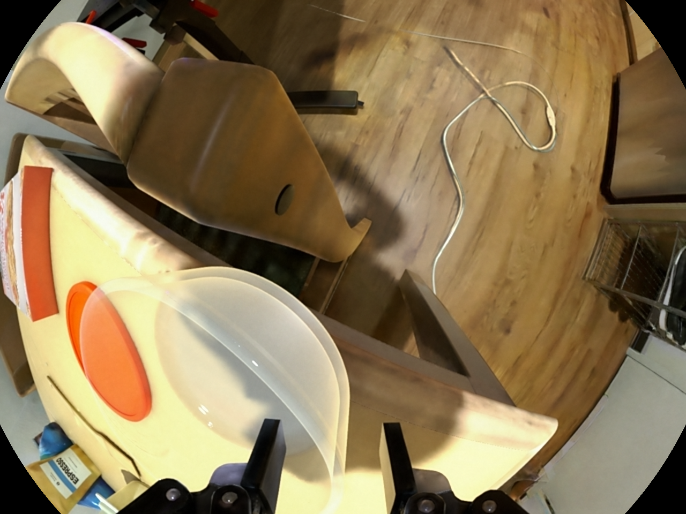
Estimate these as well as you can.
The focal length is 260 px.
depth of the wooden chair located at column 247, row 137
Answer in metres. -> 0.042 m
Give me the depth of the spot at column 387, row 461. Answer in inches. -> 2.9 in
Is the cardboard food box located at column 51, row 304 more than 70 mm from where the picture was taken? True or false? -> true
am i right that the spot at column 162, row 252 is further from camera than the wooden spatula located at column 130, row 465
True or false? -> false
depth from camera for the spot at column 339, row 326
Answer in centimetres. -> 22.2 cm
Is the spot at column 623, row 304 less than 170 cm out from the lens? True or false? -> true
